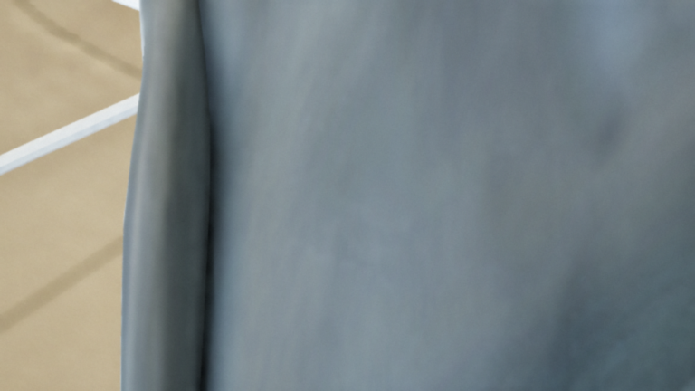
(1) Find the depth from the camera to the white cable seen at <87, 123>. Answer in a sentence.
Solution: It's about 58.5 cm away.
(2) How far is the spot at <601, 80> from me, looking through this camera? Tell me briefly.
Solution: Maybe 42.1 cm.
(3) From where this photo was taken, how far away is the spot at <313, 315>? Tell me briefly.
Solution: 47.3 cm, roughly.
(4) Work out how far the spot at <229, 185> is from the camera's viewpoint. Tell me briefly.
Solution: 49.8 cm from the camera.
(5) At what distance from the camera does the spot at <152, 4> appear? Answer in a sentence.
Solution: Its depth is about 50.2 cm.
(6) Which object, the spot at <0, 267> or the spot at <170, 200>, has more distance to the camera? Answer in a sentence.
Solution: The spot at <0, 267>, it's more distant.
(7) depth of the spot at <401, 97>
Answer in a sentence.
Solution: It's roughly 45.2 cm from the lens.
